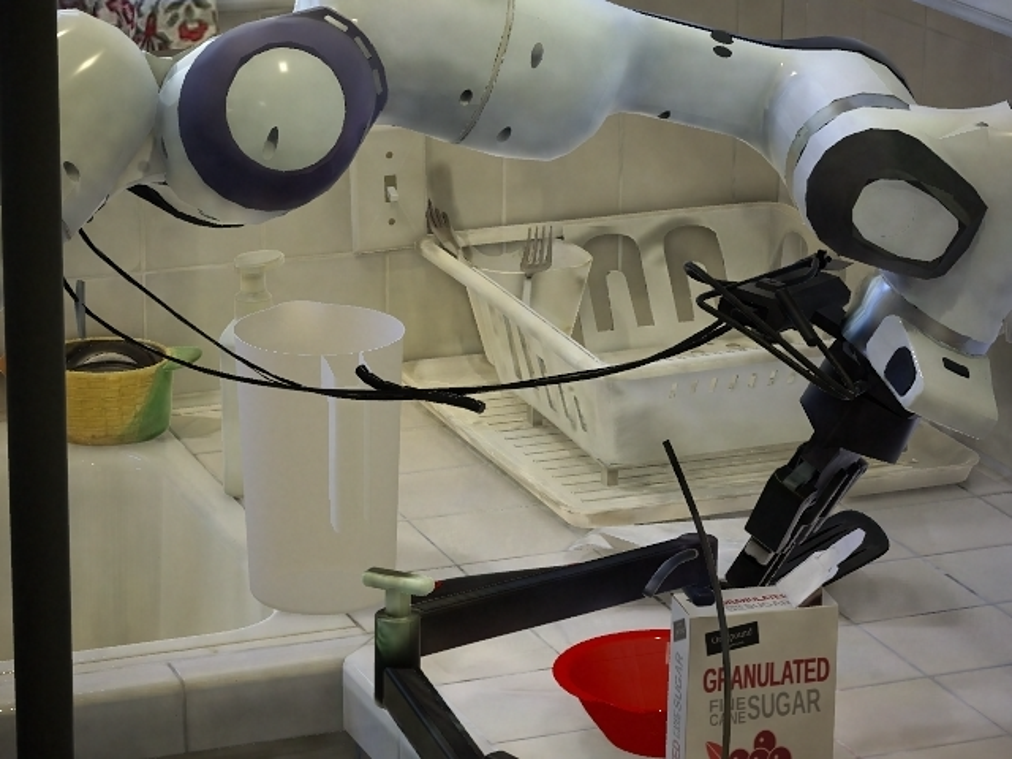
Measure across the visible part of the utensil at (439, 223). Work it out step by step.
Physical size ≈ 5.5 cm
Opposite edges: (428, 199), (454, 254)
Size in pixels = √((454 - 428)² + (254 - 199)²) = 61 px
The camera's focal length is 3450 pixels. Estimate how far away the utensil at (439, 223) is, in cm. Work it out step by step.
Depth = focal length × physical size / size in pixels = 3450 × 5.5 / 61 = 311.1 cm
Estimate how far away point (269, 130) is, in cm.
189.5
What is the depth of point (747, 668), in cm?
205.7
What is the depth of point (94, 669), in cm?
240.8
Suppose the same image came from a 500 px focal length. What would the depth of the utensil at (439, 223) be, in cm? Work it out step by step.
Depth = focal length × physical size / size in pixels = 500 × 5.5 / 61 = 45.1 cm
